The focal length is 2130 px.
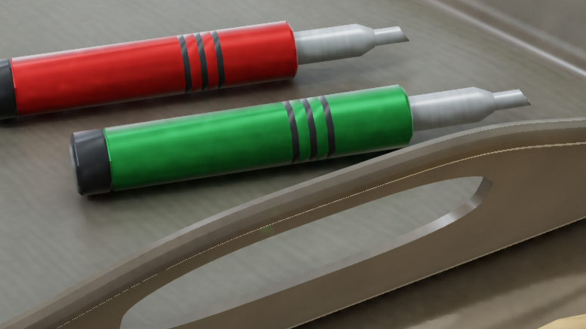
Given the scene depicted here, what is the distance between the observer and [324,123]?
1.529 feet

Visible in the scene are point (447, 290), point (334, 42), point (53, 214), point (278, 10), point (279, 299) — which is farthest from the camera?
point (278, 10)

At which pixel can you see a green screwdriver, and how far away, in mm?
[366, 123], 467 mm

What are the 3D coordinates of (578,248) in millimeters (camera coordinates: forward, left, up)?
(440, -59, -17)

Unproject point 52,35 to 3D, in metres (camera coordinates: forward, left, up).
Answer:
(0.552, 0.062, 0.033)

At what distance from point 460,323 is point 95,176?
0.091 meters

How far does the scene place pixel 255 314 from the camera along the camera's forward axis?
0.399m

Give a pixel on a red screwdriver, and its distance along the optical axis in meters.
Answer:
(236,46), 0.506 meters

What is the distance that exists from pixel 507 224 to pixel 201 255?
0.083 m

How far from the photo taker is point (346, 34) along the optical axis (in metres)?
0.512

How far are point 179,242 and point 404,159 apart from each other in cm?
4.5

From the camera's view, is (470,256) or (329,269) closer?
(329,269)

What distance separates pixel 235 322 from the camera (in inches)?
15.64

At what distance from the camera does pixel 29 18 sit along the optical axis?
1.851ft

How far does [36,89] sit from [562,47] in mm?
127

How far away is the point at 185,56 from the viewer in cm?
50.4

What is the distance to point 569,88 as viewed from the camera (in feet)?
1.643

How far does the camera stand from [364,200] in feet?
1.256

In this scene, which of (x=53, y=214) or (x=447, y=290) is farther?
(x=53, y=214)
